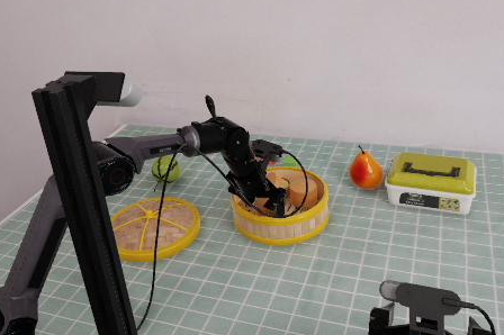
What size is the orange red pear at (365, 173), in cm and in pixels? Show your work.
Actual size ≈ 8.1 cm
Endpoints: (353, 160), (377, 185)
Size in pixels = sqrt((377 - 353)^2 + (185 - 160)^2) = 35 px
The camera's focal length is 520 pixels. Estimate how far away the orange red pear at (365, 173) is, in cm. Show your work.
Depth = focal length * actual size / size in pixels = 520 * 8.1 / 35 = 120.3 cm
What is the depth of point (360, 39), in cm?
136.1
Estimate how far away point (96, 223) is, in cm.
51.9
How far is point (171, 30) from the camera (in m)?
1.555
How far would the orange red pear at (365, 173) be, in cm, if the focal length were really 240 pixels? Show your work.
Depth = focal length * actual size / size in pixels = 240 * 8.1 / 35 = 55.5 cm
